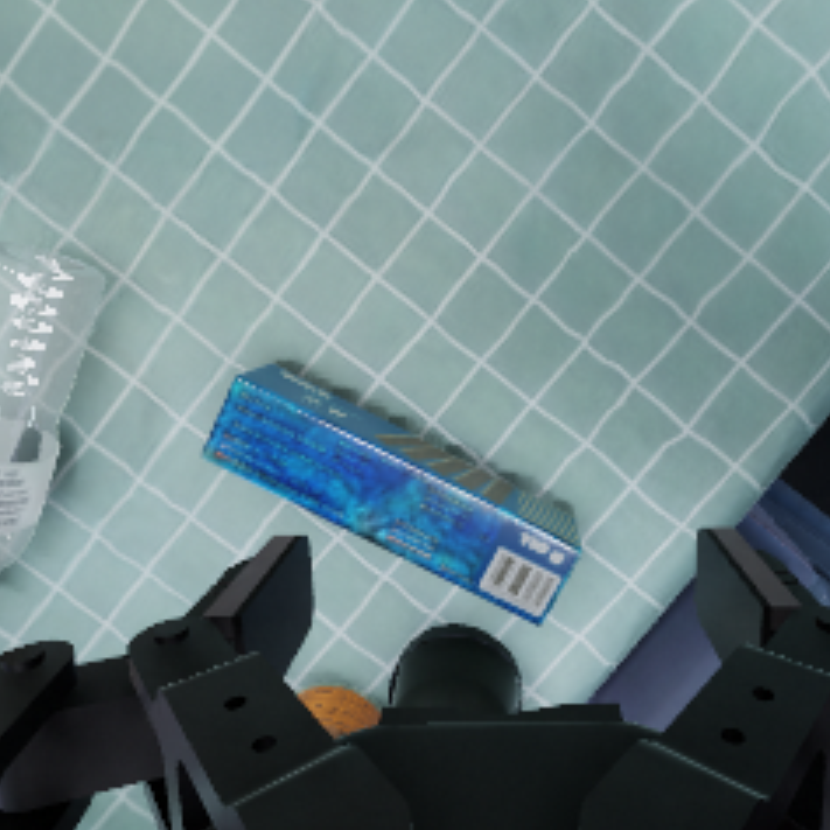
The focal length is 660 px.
the blue box, width
(in millimetres) Format: JSON
Answer: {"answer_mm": 65}
How far is the blue box from me, looking through this camera in millimetres? Format: JSON
Answer: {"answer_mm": 352}
